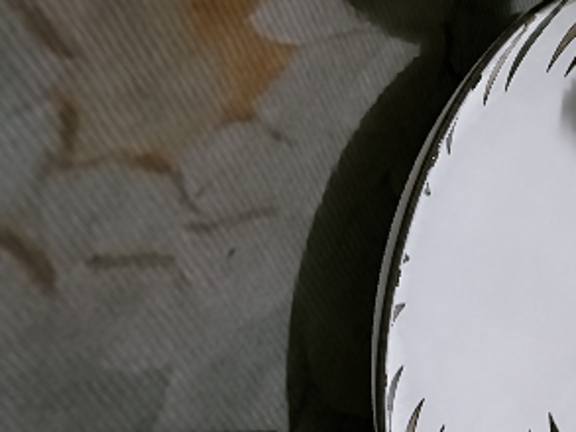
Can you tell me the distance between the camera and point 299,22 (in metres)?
0.17

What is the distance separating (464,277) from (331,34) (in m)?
0.09

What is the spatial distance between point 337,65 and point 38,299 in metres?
0.09

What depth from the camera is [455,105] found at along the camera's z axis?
0.16 meters

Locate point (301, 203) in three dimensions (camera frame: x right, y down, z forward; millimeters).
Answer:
(3, -4, 177)

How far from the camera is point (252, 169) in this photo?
0.17 m

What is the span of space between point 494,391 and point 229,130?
0.451ft

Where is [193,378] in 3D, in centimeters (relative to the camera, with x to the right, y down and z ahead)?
(-2.3, 3.9, 16.6)

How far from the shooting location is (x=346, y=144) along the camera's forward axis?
18.3 cm

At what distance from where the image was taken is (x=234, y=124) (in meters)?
0.16

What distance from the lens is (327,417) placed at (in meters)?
0.20

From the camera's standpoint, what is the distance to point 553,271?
24.5cm

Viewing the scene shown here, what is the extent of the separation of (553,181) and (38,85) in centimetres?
17.8

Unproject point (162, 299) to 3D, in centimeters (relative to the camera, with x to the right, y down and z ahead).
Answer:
(-2.9, 1.9, 15.6)

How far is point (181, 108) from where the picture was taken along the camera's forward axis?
0.491 ft

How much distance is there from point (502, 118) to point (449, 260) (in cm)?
4.8

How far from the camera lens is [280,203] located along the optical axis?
0.17 meters
